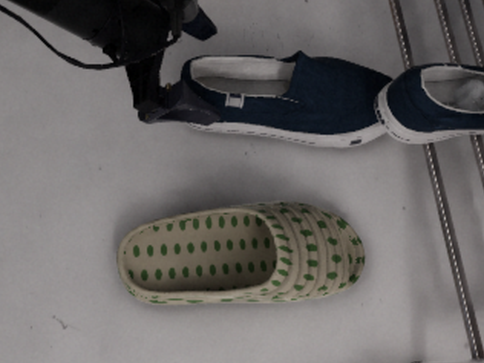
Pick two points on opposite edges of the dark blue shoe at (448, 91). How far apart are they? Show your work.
Physical size ≈ 7.7 cm
Endpoints: (448, 63), (448, 137)
Apparent size = 137 - 63 = 74 px
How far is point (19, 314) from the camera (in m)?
0.496
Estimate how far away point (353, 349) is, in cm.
55.1
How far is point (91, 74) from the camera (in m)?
0.590
